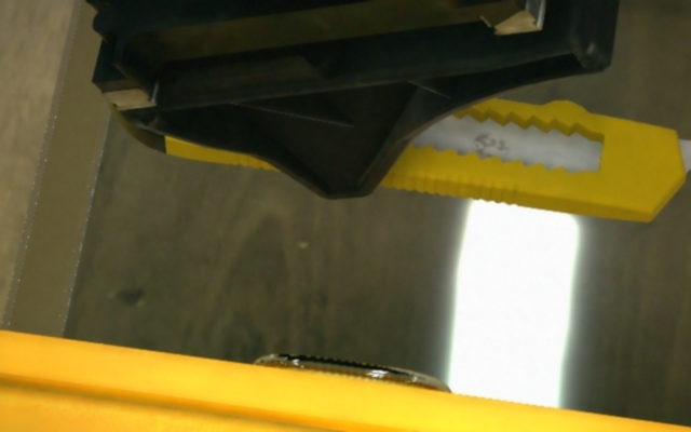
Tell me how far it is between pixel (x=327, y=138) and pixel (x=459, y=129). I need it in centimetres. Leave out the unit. 4.1
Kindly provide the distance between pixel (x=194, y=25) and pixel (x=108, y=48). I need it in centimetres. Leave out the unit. 2.4
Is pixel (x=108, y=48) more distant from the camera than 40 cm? Yes.
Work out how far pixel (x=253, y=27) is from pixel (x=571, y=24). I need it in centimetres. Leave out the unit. 5.7
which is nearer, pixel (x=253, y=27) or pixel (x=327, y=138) pixel (x=253, y=27)
